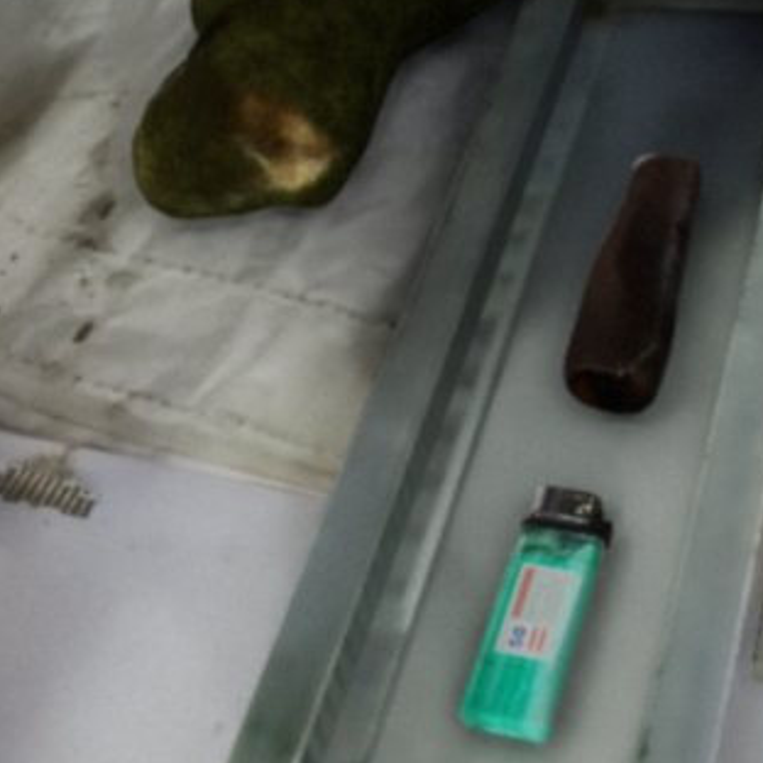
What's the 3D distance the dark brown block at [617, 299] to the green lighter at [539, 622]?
Close to 114 mm.
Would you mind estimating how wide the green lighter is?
I'd say 26 mm.
